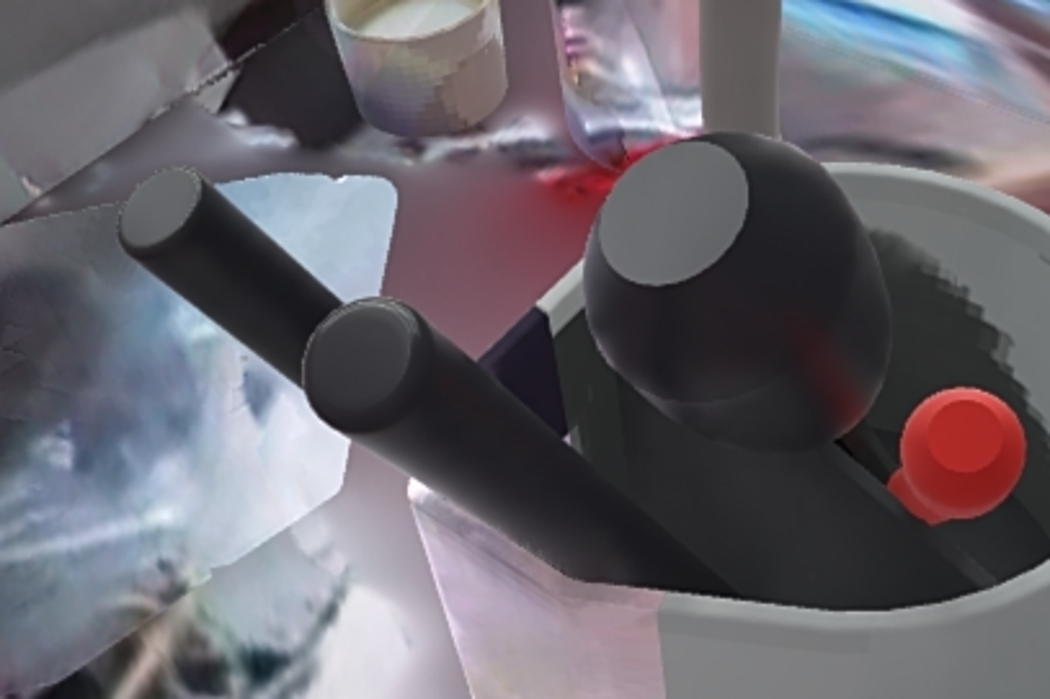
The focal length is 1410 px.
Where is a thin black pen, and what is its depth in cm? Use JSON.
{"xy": [187, 207], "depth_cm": 15.2}
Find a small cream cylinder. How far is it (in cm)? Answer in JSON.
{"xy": [421, 3], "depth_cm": 47.5}
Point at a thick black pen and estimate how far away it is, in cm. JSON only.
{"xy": [414, 408], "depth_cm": 13.2}
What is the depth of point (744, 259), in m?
0.17
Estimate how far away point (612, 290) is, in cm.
17.5
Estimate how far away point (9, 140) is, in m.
0.44
